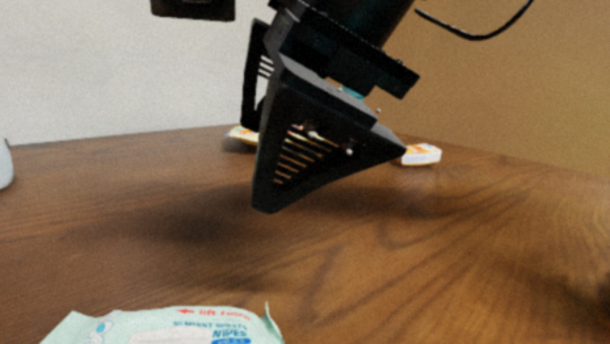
Distance between pixel (525,193) and pixel (366,137) please
1: 971 millimeters 2: 489 millimeters
Answer: 2
Distance between pixel (442,204) and pixel (40,159) please
1: 292 millimeters 2: 573 millimeters
Answer: 2
Distance between pixel (4,217) and pixel (120,188) please
1: 115 millimeters 2: 161 millimeters
Answer: 1
Estimate depth: pixel (366,137).
1: 34 millimeters 2: 16 millimeters 3: 71 millimeters 4: 148 millimeters
Answer: 4
Is pixel (4,217) in front of pixel (442,204), as seen from the camera?
1: No 2: Yes
Answer: 2
Now determine: pixel (120,188) or pixel (40,159), which is farther from the camera?
1: pixel (40,159) 2: pixel (120,188)
Answer: 1
Compared with pixel (525,193), is pixel (432,104) closer to the camera?
1: Yes 2: No
Answer: 2
